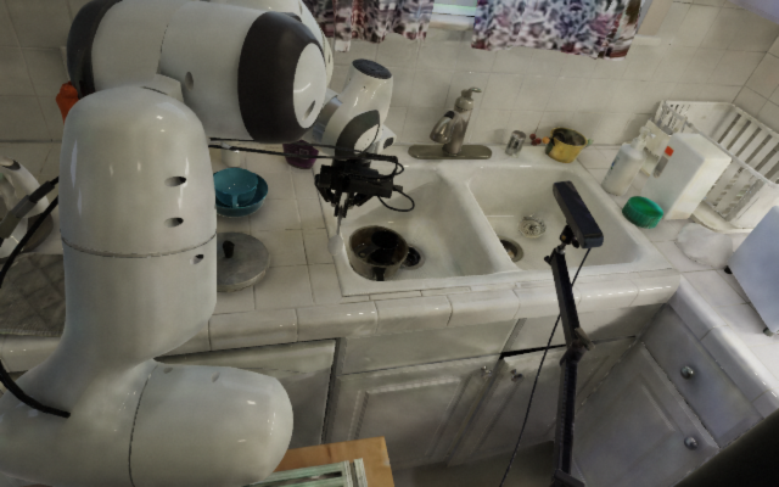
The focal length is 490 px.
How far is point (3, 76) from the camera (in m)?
1.07
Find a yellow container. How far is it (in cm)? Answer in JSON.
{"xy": [567, 149], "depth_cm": 147.9}
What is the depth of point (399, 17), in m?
1.11
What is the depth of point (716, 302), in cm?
115.1
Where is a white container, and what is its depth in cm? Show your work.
Location: (676, 185)
Opposite edges: (658, 159), (705, 194)
Apparent size = √((705 − 658)² + (194 − 159)²) = 59 px
True size ≈ 15.3 cm
Depth = focal length × true size ÷ apparent size = 490 × 15.3 ÷ 59 = 127.1 cm
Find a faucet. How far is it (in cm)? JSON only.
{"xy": [459, 122], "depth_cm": 129.3}
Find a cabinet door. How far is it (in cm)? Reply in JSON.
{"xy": [442, 397], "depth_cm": 128.0}
